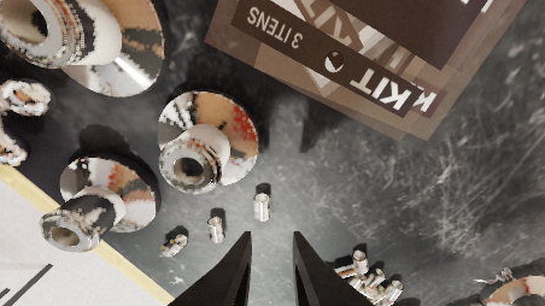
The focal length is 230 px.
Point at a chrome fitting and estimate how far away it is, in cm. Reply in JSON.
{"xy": [227, 134], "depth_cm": 12.1}
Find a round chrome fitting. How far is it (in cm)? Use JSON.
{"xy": [92, 188], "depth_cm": 13.0}
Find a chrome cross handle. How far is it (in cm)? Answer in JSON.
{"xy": [9, 98], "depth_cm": 9.9}
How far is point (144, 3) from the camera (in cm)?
9.7
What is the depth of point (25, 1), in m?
0.074
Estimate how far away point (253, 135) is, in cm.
12.7
